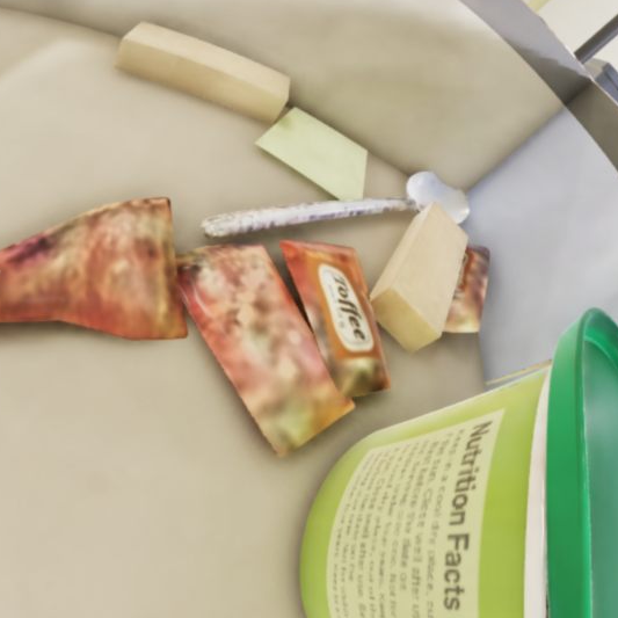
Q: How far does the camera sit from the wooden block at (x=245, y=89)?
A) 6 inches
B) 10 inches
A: A
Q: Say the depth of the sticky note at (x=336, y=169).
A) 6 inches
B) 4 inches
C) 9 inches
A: A
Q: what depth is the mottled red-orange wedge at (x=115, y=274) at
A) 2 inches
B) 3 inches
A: B
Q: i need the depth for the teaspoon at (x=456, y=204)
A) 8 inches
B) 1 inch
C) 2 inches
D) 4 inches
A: A
